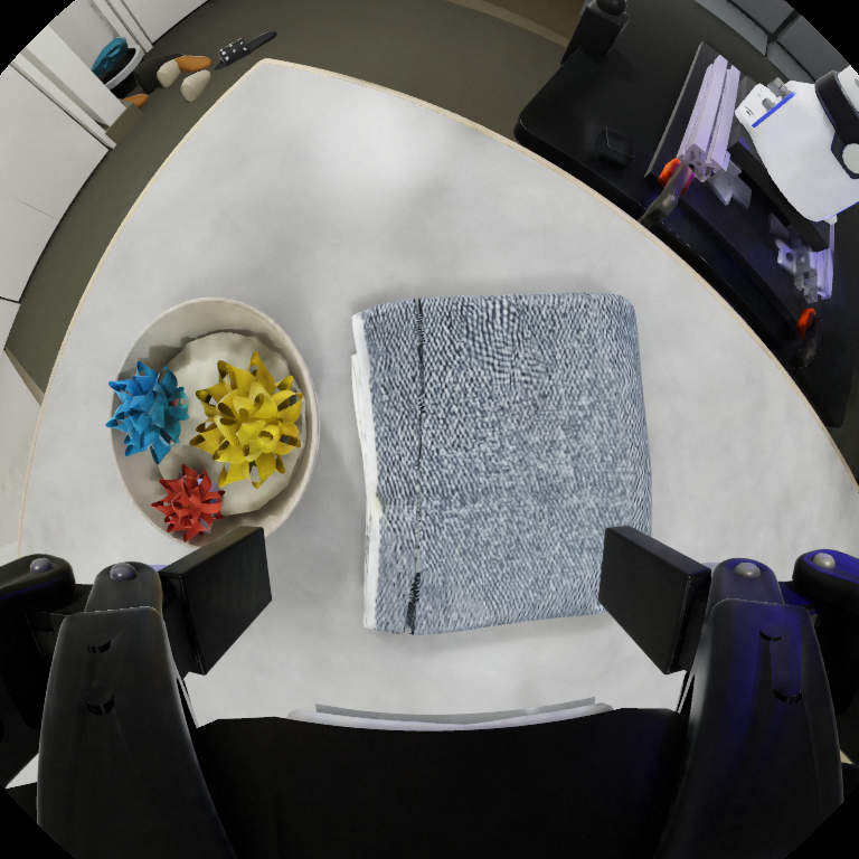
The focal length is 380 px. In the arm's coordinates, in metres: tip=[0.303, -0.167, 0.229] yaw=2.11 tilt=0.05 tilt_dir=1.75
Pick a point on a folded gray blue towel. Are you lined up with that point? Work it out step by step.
Folded gray blue towel: at (506, 381)
Spot straight below the gripper: (422, 471)
Error right in the picture ≈ 0.053 m
Error up in the picture ≈ 0.058 m
Picture right, in the arm's axes = (cos(yaw), sin(yaw)) = (cos(2.11), sin(2.11)) = (-0.513, 0.858)
Picture up, in the arm's axes = (-sin(yaw), cos(yaw)) = (-0.858, -0.513)
Move = error right × picture right + error up × picture up = 0.053 × (-0.513, 0.858) + 0.058 × (-0.858, -0.513) = (-0.077, 0.016) m
New position = tip + move = (0.303, -0.167) + (-0.077, 0.016) = (0.226, -0.151) m
Length of the move = √((-0.077)² + 0.016²) = 0.079 m
Lined up (within 0.02 m)? 0.079 ≥ 0.02, so no
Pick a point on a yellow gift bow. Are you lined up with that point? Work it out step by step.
Yellow gift bow: at (234, 430)
Spot straight below the gripper: (422, 471)
Error right in the picture ≈ -0.102 m
Error up in the picture ≈ 0.030 m
Picture right, in the arm's axes = (cos(yaw), sin(yaw)) = (cos(2.11), sin(2.11)) = (-0.513, 0.858)
Picture up, in the arm's axes = (-sin(yaw), cos(yaw)) = (-0.858, -0.513)
Move = error right × picture right + error up × picture up = -0.102 × (-0.513, 0.858) + 0.030 × (-0.858, -0.513) = (0.027, -0.103) m
New position = tip + move = (0.303, -0.167) + (0.027, -0.103) = (0.330, -0.270) m
Length of the move = √(0.027² + (-0.103)²) = 0.106 m
Lined up (within 0.02 m)? 0.106 ≥ 0.02, so no
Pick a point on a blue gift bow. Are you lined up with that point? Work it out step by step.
Blue gift bow: at (160, 423)
Spot straight below the gripper: (422, 471)
Error right in the picture ≈ -0.153 m
Error up in the picture ≈ 0.033 m
Picture right, in the arm's axes = (cos(yaw), sin(yaw)) = (cos(2.11), sin(2.11)) = (-0.513, 0.858)
Picture up, in the arm's axes = (-sin(yaw), cos(yaw)) = (-0.858, -0.513)
Move = error right × picture right + error up × picture up = -0.153 × (-0.513, 0.858) + 0.033 × (-0.858, -0.513) = (0.050, -0.148) m
New position = tip + move = (0.303, -0.167) + (0.050, -0.148) = (0.353, -0.315) m
Length of the move = √(0.050² + (-0.148)²) = 0.156 m
Lined up (within 0.02 m)? 0.156 ≥ 0.02, so no
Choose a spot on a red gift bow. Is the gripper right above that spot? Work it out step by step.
Red gift bow: at (195, 501)
Spot straight below the gripper: (422, 471)
Error right in the picture ≈ -0.135 m
Error up in the picture ≈ -0.013 m
Picture right, in the arm's axes = (cos(yaw), sin(yaw)) = (cos(2.11), sin(2.11)) = (-0.513, 0.858)
Picture up, in the arm's axes = (-sin(yaw), cos(yaw)) = (-0.858, -0.513)
Move = error right × picture right + error up × picture up = -0.135 × (-0.513, 0.858) + (-0.013) × (-0.858, -0.513) = (0.080, -0.109) m
New position = tip + move = (0.303, -0.167) + (0.080, -0.109) = (0.383, -0.276) m
Length of the move = √(0.080² + (-0.109)²) = 0.135 m
Lined up (within 0.02 m)? 0.135 ≥ 0.02, so no
